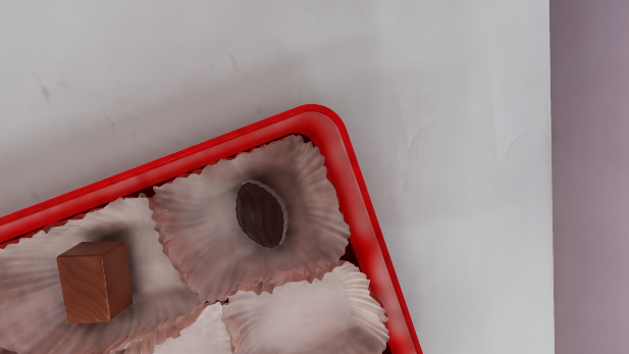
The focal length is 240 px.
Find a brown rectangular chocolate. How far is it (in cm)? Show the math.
Position in the image: (102, 294)
Edges: (90, 241), (99, 322)
Apparent size = sqrt((99 - 90)**2 + (322 - 241)**2) = 81 px
Physical size ~ 3.7 cm
Depth = focal length * physical size / apparent size = 240 * 3.7 / 81 = 11.0 cm
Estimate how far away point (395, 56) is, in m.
0.137
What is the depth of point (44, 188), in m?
0.120
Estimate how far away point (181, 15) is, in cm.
11.9
